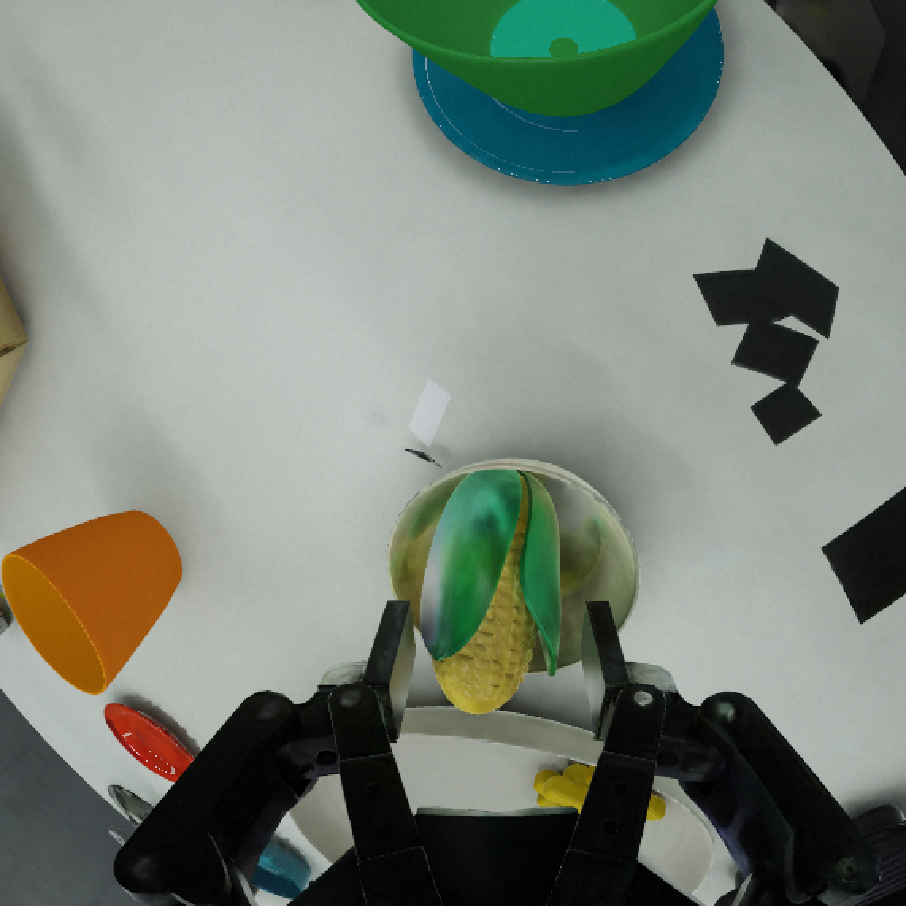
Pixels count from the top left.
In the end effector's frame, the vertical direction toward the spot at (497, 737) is down.
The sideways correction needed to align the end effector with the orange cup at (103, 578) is 0.171 m left.
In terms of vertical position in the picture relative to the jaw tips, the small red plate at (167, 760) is further down.
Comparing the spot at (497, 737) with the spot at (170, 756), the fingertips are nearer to the spot at (497, 737).
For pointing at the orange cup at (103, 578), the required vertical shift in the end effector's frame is down.
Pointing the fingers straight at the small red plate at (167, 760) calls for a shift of 0.281 m left and 0.256 m down.
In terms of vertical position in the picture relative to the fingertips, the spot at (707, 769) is further down.
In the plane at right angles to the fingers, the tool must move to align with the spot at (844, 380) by 0.120 m right and 0.072 m up.
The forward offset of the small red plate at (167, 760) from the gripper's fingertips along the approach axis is 0.099 m.
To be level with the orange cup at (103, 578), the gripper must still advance 0.023 m.
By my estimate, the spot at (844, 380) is 0.159 m from the camera.
